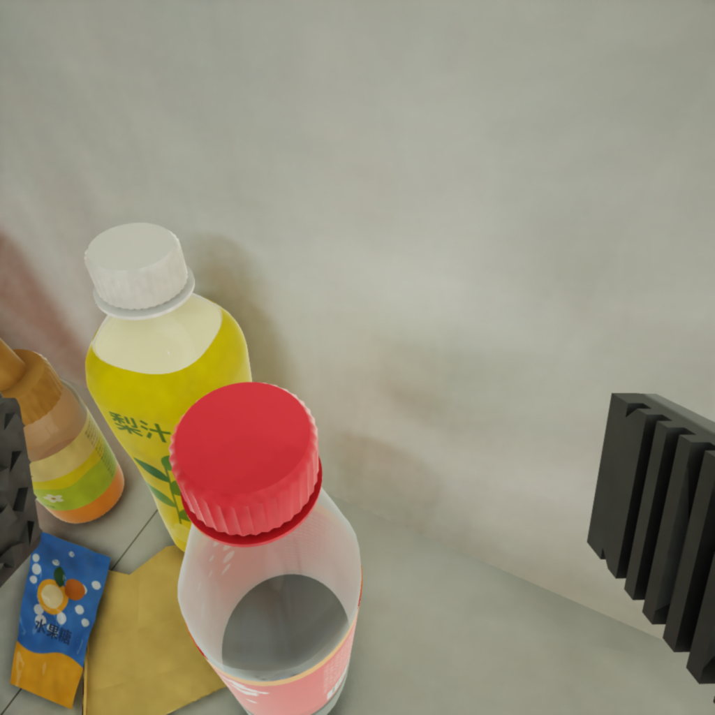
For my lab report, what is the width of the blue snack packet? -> Around 1.6 in.
